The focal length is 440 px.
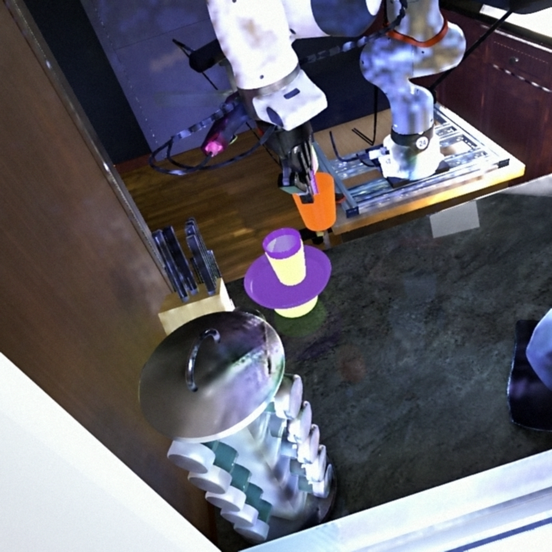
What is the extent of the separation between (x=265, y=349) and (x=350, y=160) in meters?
1.081

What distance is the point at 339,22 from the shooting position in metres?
0.522

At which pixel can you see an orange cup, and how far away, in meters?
(320, 213), 0.766 meters

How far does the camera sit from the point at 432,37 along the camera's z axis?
102.1cm

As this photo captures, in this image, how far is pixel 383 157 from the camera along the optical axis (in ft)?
4.631

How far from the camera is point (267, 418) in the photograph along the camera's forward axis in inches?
19.34

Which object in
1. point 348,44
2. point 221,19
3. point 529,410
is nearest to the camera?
point 221,19

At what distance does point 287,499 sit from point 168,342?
272 millimetres

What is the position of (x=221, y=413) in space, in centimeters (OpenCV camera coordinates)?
(-5.3, 13.4, 42.8)

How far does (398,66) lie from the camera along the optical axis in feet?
3.600

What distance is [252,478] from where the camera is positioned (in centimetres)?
55.0

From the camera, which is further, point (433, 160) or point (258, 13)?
point (433, 160)

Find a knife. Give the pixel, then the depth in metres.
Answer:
(179,288), 0.728 metres

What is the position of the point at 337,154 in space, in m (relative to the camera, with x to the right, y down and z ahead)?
(0.207, -0.407, 1.477)

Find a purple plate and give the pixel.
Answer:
(258, 284)

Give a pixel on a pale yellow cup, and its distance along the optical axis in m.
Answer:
(286, 269), 0.871 m

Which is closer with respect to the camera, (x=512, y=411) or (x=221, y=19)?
(x=221, y=19)

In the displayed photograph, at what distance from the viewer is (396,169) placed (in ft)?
4.306

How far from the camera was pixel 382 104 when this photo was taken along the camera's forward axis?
68.20 inches

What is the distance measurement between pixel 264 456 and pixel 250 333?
0.466 feet

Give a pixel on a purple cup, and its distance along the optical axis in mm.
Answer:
[284,241], 911 mm

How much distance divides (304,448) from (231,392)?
14.5 cm
